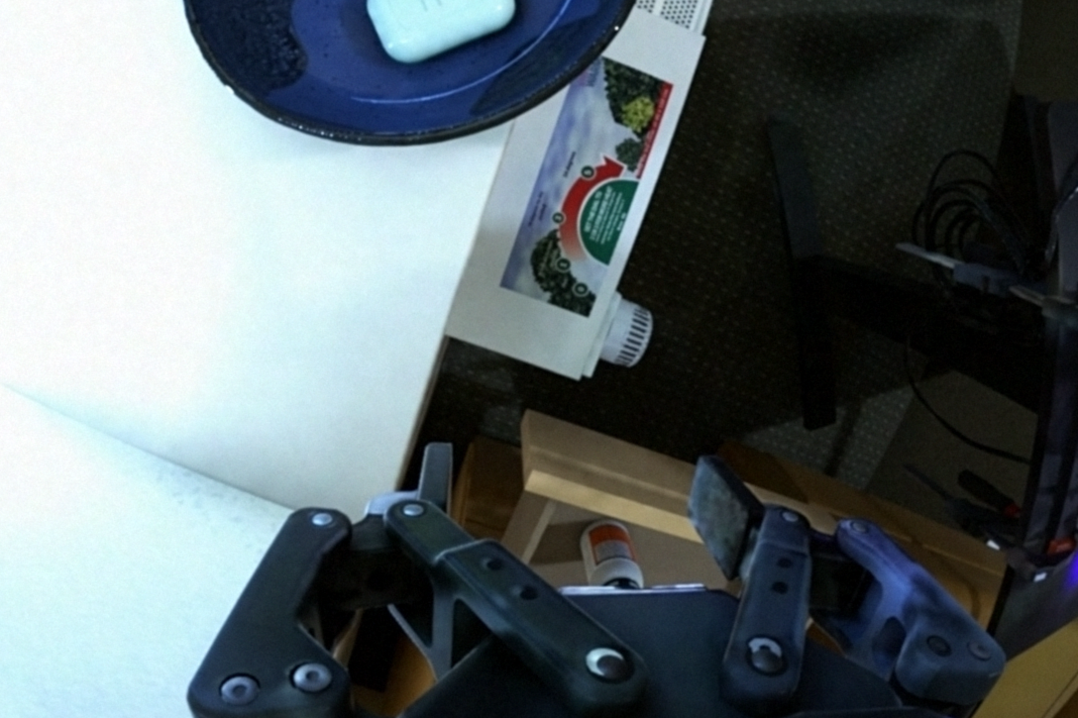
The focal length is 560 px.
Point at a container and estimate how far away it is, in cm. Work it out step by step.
Position in the image: (613, 559)
Opposite edges: (584, 561), (634, 551)
Span in pixels = sqrt((634 - 584)^2 + (561 - 551)^2) = 51 px
Physical span: about 4.8 cm
Distance from the camera = focal length * physical span / span in pixels = 560 * 4.8 / 51 = 52.7 cm
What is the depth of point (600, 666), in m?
0.07
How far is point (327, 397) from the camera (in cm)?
29.1
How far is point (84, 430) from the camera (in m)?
0.31
